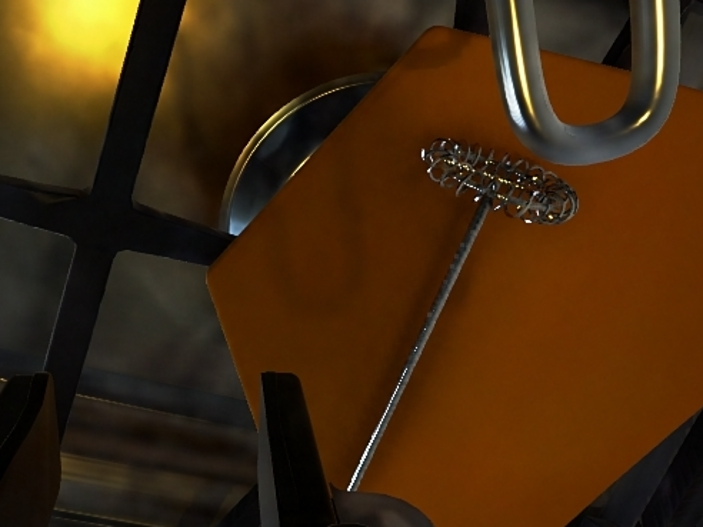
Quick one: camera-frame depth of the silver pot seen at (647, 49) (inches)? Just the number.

4.0

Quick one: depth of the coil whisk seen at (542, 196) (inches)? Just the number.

7.7

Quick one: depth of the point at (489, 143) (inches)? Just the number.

8.8

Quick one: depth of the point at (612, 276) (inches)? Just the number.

10.0

